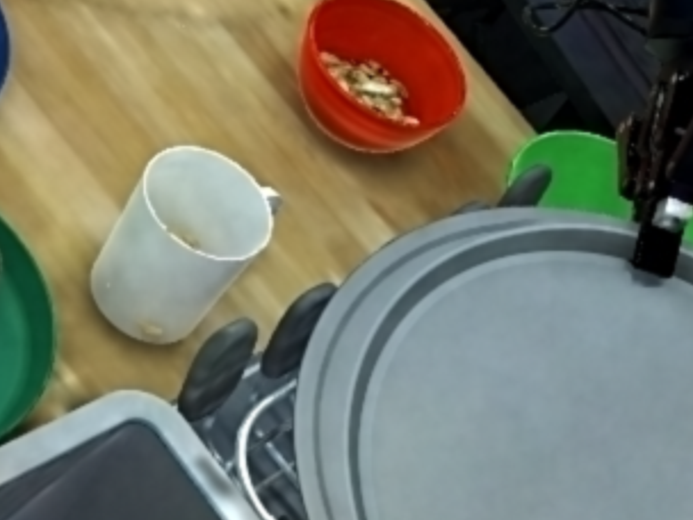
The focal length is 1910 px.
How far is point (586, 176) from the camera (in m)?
1.210
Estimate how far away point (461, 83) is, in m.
1.185
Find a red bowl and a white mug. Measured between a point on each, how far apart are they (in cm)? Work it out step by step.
Red bowl: at (427, 58), depth ≈ 120.8 cm
White mug: at (194, 179), depth ≈ 100.9 cm
Gap in the image plane ≈ 15.2 cm
Depth gap = 120.8 - 100.9 = 19.9 cm
Distance = √(gap in the image plane² + depth gap²) = √(15.2² + 19.9²) = 25.0 cm
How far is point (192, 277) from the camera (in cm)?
96.5
